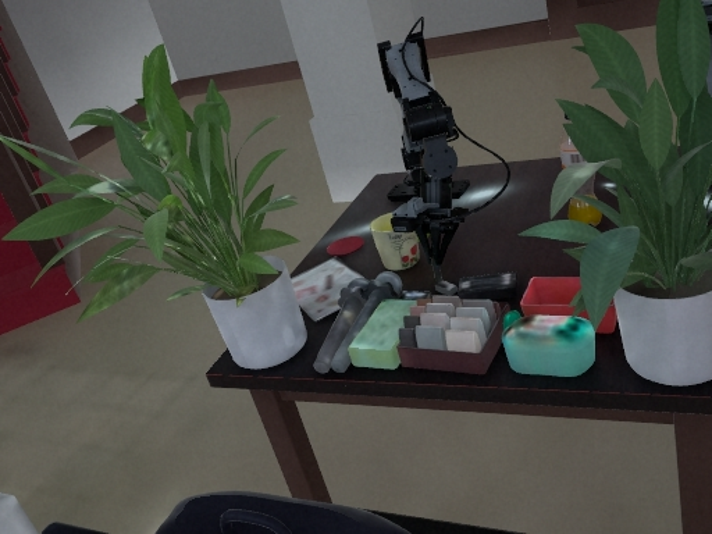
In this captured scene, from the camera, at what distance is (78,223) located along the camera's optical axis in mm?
1155

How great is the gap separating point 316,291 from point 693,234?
0.768 m

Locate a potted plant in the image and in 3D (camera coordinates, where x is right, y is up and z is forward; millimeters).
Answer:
(269, 296), at (-147, -50, 1245)

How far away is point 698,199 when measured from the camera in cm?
95.9

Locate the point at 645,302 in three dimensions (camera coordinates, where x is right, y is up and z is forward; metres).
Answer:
(0.370, -0.045, 0.942)

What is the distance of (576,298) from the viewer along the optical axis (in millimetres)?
988

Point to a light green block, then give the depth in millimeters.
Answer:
(373, 348), 1207 millimeters

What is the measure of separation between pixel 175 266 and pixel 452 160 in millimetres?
508

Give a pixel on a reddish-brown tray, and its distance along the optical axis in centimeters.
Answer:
[406,360], 119.2 centimeters

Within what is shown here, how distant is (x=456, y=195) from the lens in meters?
1.735

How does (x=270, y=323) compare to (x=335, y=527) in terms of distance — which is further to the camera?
(x=270, y=323)

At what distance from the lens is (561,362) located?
1067mm

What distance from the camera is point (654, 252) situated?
0.936 meters

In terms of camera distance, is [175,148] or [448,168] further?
[448,168]

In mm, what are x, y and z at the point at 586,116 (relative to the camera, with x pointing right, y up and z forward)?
(284, 186, 909)

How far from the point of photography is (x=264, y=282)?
130.8cm

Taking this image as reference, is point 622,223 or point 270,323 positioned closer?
point 622,223

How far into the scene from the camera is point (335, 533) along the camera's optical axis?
0.760 metres

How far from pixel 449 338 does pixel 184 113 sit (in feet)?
1.838

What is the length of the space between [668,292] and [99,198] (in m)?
0.862
